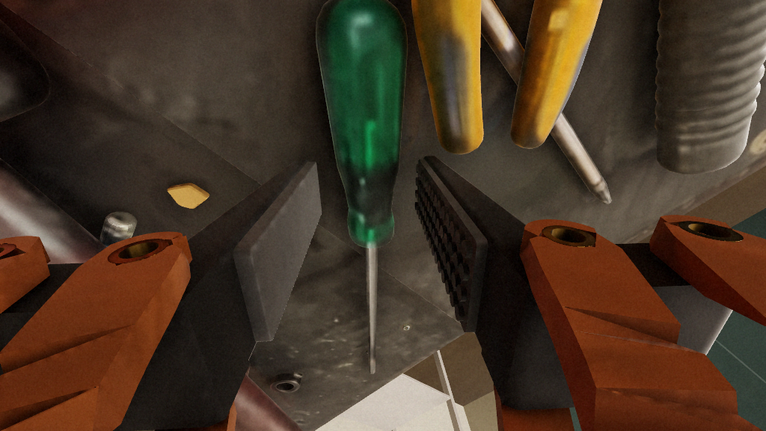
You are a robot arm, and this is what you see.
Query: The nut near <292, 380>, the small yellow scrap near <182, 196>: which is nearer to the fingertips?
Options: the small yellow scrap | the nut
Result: the small yellow scrap
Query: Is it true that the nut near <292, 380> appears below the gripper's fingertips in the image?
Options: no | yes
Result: yes
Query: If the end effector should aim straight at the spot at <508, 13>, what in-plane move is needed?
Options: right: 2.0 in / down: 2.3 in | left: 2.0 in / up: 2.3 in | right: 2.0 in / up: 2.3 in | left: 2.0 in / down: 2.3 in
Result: right: 2.0 in / up: 2.3 in
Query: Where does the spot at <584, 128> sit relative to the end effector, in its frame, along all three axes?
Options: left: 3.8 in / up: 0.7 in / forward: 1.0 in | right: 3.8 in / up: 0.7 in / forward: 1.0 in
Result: right: 3.8 in / up: 0.7 in / forward: 1.0 in
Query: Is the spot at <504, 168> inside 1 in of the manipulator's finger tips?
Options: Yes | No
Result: No
